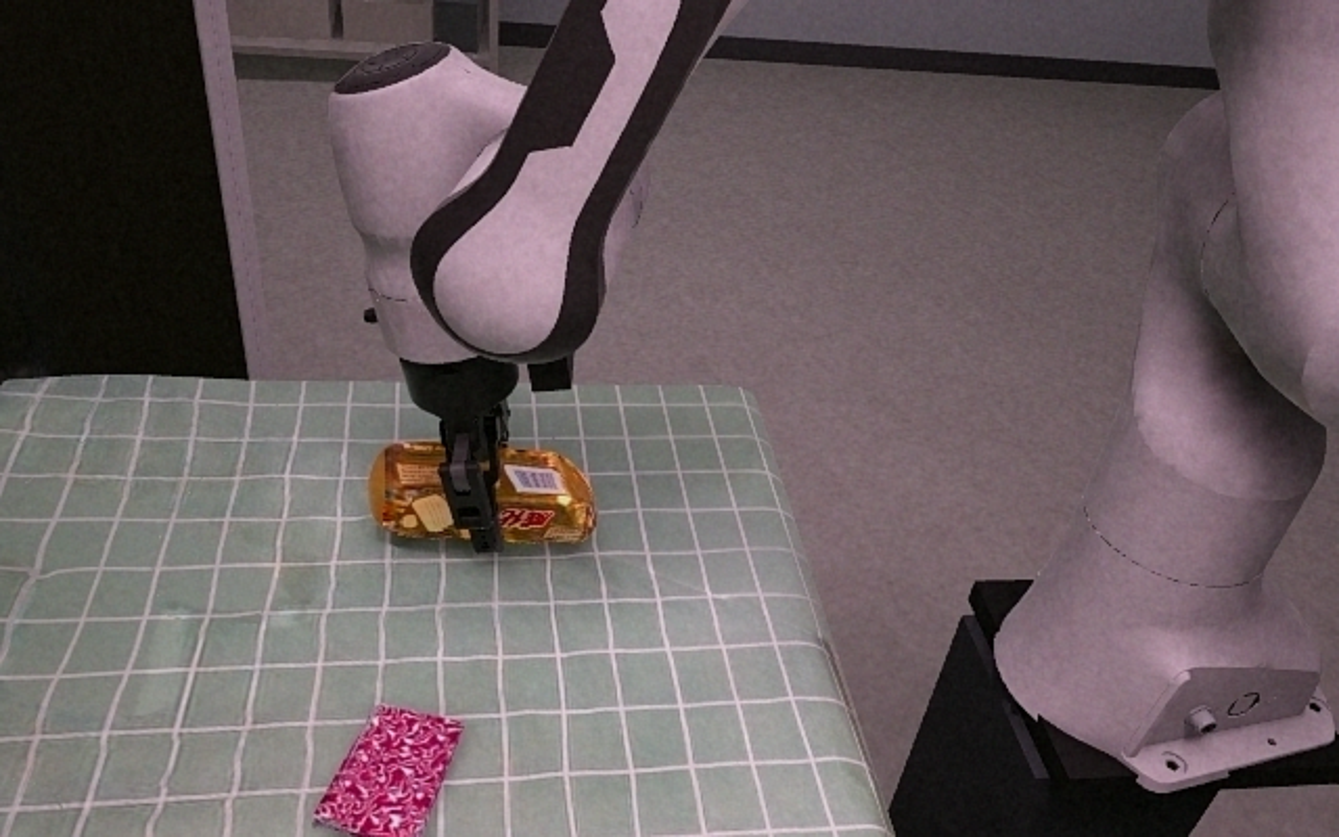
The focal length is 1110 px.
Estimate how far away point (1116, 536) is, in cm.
65.1
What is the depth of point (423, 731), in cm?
67.5
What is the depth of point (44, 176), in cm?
94.0
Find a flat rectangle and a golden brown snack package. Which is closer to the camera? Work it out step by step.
Flat rectangle: at (402, 760), depth ~ 65.8 cm
Golden brown snack package: at (553, 484), depth ~ 79.1 cm
Comparison: 65.8 < 79.1
Closer to the camera: flat rectangle
